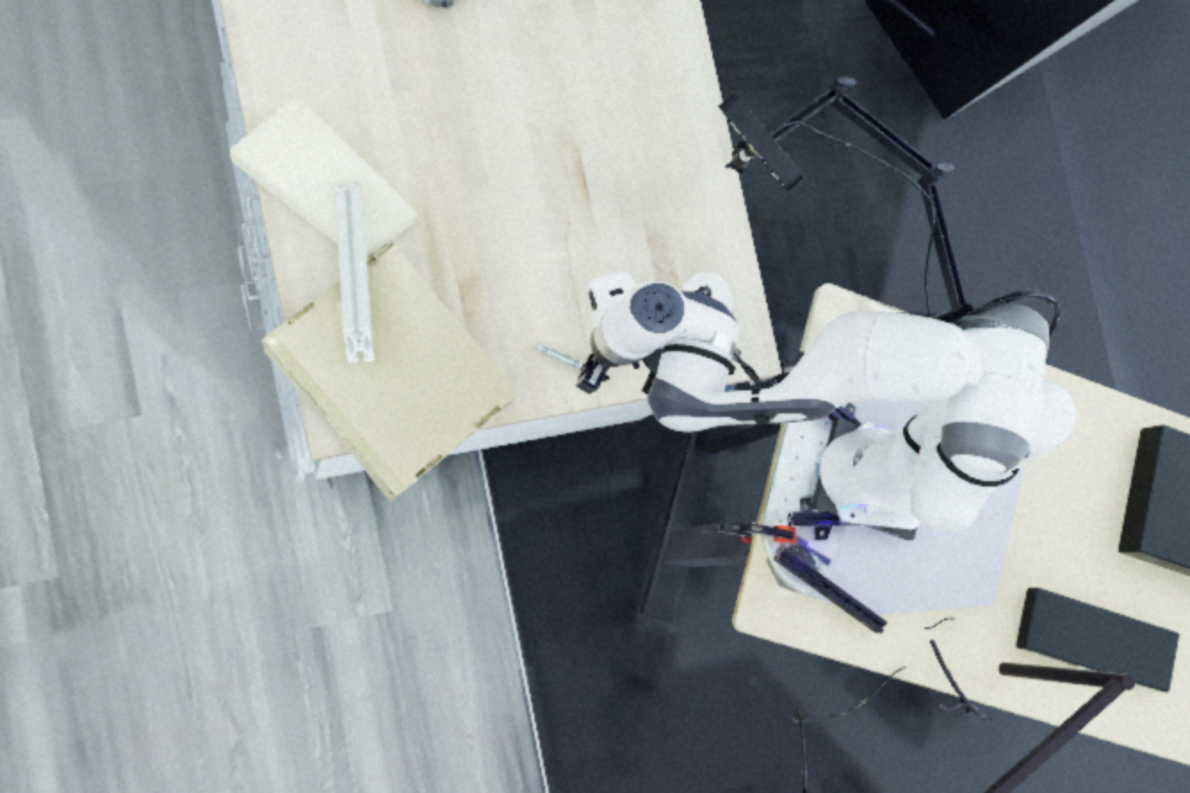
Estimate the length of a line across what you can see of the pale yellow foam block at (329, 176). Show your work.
Actual size ≈ 13.1 cm
Endpoints: (296, 211), (355, 151)
Apparent size = √((355 - 296)² + (211 - 151)²) = 84 px
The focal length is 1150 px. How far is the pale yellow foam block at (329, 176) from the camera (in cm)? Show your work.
Depth = focal length · actual size / apparent size = 1150 · 13.1 / 84 = 179.3 cm
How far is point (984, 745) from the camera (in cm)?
300.9
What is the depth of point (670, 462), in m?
2.865
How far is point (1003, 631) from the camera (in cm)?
217.7
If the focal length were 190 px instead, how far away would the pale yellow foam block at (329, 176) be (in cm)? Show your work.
Depth = focal length · actual size / apparent size = 190 · 13.1 / 84 = 29.6 cm
